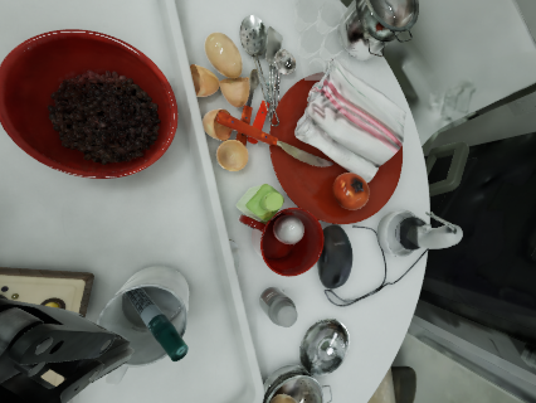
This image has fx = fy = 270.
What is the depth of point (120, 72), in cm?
33.6
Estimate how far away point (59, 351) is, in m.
0.104
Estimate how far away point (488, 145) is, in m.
1.009
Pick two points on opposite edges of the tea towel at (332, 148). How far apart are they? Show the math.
True size ~ 16.0 cm
Opposite edges: (298, 119), (369, 179)
Size in the image = sqrt((369 - 298)**2 + (179 - 119)**2) = 93 px
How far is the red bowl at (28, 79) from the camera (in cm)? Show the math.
True size ~ 16.0 cm
Opposite edges: (62, 172), (108, 35)
Size in the image = sqrt((108 - 62)**2 + (172 - 35)**2) = 145 px
Distance = focal length * true size / size in the image = 270 * 16.0 / 145 = 29.8 cm
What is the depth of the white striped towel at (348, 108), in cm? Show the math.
True size ~ 16.9 cm
Opposite edges: (316, 83), (399, 148)
Size in the image = sqrt((399 - 316)**2 + (148 - 83)**2) = 105 px
Distance = focal length * true size / size in the image = 270 * 16.9 / 105 = 43.5 cm
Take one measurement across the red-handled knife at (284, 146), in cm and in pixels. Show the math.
True size ~ 18.8 cm
Opposite edges: (216, 115), (325, 166)
Size in the image = sqrt((325 - 216)**2 + (166 - 115)**2) = 120 px
